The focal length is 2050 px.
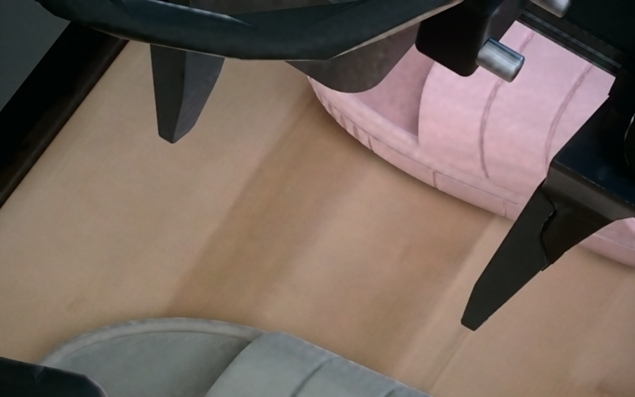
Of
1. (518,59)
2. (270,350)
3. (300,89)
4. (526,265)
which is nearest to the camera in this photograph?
(518,59)

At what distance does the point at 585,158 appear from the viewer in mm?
404

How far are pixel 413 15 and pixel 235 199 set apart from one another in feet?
1.41

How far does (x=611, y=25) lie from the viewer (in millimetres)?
410

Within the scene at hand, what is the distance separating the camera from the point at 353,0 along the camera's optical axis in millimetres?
348

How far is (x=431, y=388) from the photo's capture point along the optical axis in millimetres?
633

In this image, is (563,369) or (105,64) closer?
(563,369)

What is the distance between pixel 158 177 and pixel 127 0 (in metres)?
0.43

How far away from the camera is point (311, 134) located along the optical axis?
67.4 cm

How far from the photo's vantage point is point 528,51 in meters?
0.62

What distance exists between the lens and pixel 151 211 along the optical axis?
0.66 meters

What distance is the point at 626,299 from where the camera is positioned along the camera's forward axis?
644 millimetres

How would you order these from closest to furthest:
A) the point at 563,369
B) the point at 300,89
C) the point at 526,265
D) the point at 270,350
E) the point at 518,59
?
the point at 518,59
the point at 526,265
the point at 270,350
the point at 563,369
the point at 300,89

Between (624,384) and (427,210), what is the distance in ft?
0.28

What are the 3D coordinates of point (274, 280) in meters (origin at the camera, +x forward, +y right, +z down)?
(0.652, -0.014, 0.026)

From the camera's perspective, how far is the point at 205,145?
67.4 centimetres

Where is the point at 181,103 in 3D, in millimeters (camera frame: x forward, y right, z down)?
(470, -31, -22)

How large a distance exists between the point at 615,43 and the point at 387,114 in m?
0.24

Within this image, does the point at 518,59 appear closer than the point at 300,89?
Yes

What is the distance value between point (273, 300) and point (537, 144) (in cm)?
10.0

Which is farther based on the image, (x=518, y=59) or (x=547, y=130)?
(x=547, y=130)

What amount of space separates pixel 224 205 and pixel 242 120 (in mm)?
32

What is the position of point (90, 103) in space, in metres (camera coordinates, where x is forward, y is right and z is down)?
(0.683, -0.075, -0.032)
